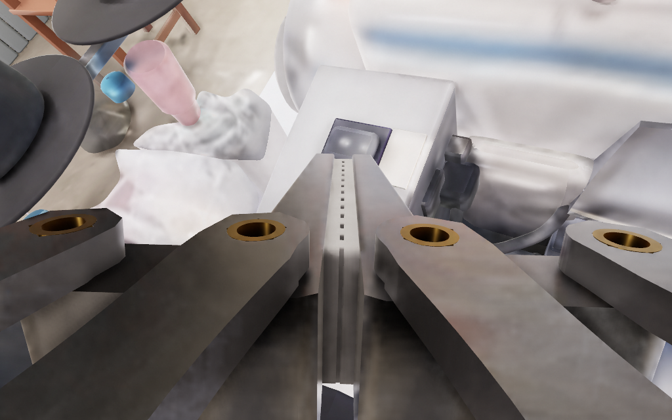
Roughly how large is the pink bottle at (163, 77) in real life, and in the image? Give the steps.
Actual size ≈ 7.5 cm
Edge pixels: (133, 45), (200, 116)
Size in the image = √((200 - 133)² + (116 - 45)²) = 98 px
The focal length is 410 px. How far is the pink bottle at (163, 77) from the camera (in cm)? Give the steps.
Distance from the camera = focal length · actual size / size in the image = 410 · 7.5 / 98 = 31.4 cm
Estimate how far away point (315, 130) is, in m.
0.165
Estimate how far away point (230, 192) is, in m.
0.326
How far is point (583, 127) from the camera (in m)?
0.141
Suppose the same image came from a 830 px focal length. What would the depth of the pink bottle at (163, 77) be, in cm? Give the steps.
Distance from the camera = focal length · actual size / size in the image = 830 · 7.5 / 98 = 63.5 cm
